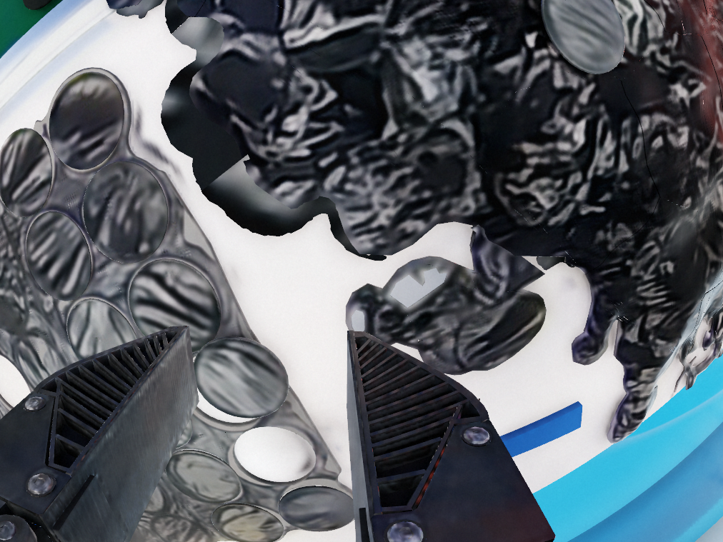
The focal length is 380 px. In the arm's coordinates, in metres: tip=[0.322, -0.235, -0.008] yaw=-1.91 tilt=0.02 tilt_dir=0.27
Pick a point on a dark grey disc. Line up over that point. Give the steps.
Dark grey disc: pixel (234, 384)
Spot straight below the gripper: (298, 317)
Gap right in the picture ≈ -0.026 m
Gap up in the picture ≈ -0.028 m
Picture right, in the arm's axes = (cos(yaw), sin(yaw)) = (cos(-1.91), sin(-1.91)) = (-0.333, -0.943)
Picture up, in the arm's axes = (-sin(yaw), cos(yaw)) = (0.943, -0.333)
Move = gap right × picture right + gap up × picture up = -0.026 × (-0.333, -0.943) + (-0.028) × (0.943, -0.333) = (-0.018, 0.034) m
Target = tip + move = (0.322, -0.235) + (-0.018, 0.034) = (0.304, -0.201) m
Length of the move = √((-0.018)² + 0.034²) = 0.038 m
Lined up to begin with (within 0.02 m)? 0.038 ≥ 0.02, so no
